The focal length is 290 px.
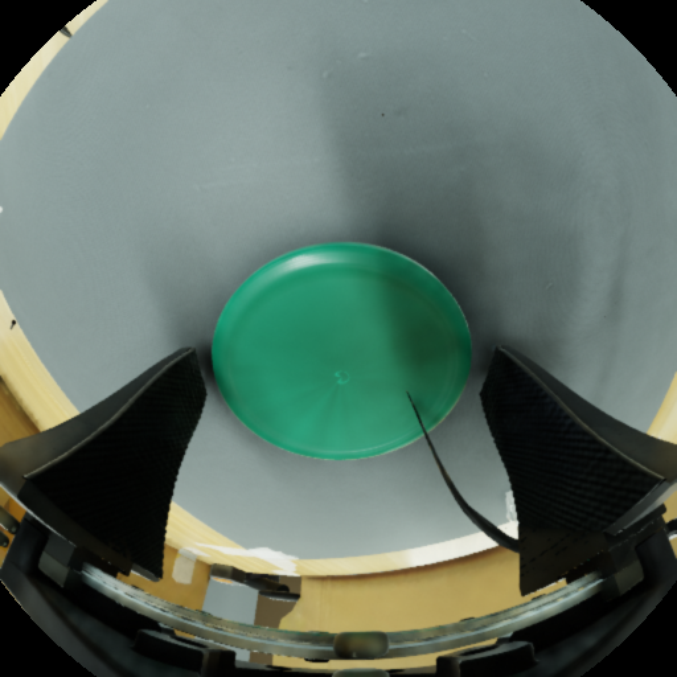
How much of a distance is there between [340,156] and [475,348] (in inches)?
2.99

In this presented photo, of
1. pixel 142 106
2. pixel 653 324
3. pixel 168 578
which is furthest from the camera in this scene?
pixel 168 578

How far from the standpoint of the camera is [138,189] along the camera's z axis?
0.218ft

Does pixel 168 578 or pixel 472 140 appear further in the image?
pixel 168 578

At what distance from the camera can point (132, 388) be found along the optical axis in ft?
0.20

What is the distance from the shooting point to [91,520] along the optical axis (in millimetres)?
35

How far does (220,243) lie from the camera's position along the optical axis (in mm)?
77

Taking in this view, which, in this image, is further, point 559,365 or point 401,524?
point 401,524

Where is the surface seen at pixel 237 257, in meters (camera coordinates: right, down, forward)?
(-0.030, -0.024, 0.079)

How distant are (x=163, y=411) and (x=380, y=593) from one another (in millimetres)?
342

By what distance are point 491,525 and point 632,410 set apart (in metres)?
0.16

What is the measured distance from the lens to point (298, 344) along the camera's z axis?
8.8 cm

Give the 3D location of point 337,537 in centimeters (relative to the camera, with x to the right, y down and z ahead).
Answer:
(-0.1, 15.7, 18.9)

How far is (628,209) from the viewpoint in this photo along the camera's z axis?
60 millimetres

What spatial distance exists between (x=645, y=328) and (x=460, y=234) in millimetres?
126

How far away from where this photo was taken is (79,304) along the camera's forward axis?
0.287 ft

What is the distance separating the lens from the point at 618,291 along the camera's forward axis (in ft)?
0.26
